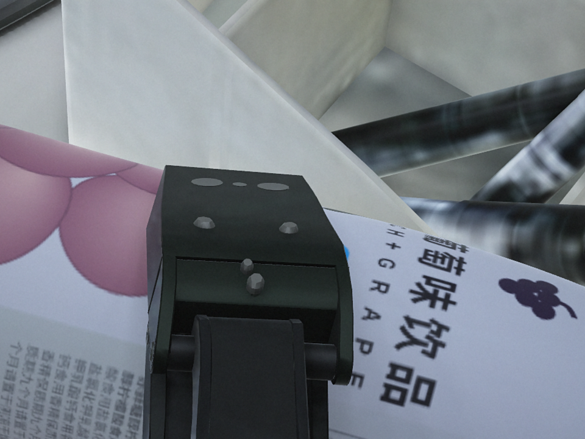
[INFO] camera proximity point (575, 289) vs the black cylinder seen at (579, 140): Point (575, 289)
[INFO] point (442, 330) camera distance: 32.3 cm
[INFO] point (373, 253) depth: 33.3 cm
